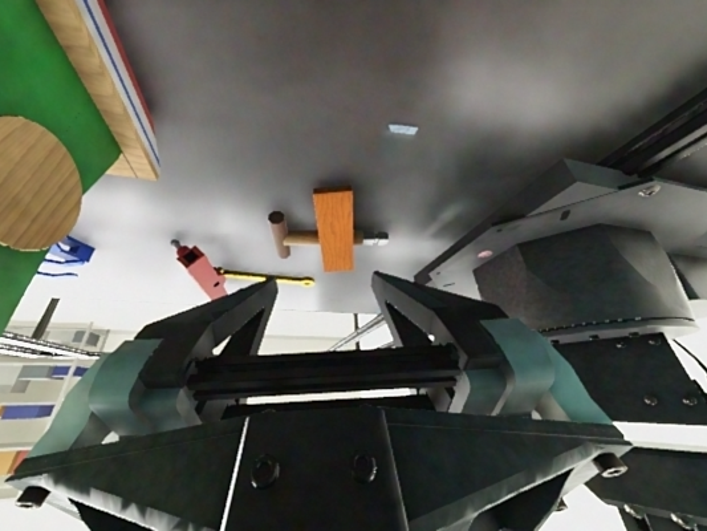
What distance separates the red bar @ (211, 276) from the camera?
About 10.5 inches from the camera.

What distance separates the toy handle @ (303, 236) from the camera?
About 9.5 inches from the camera.

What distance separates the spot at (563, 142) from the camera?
About 7.3 inches from the camera.

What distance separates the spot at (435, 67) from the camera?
About 5.3 inches from the camera.

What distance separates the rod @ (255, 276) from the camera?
About 12.8 inches from the camera.

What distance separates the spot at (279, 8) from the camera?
About 4.1 inches from the camera.

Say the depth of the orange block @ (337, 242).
The orange block @ (337, 242) sits about 8.9 inches away.

